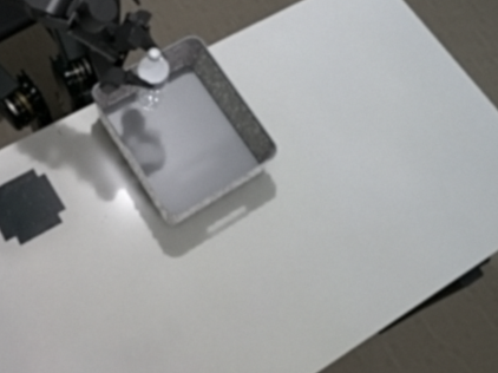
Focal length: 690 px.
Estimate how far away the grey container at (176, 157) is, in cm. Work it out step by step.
Real span ≈ 29.8 cm
Edge pixels: (127, 161), (238, 90)
Apparent span = √((238 − 127)² + (161 − 90)²) = 132 px
Depth = focal length × real span / apparent span = 690 × 29.8 / 132 = 155.8 cm
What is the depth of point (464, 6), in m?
2.853
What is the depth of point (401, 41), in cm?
179.8
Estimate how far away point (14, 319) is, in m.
1.443
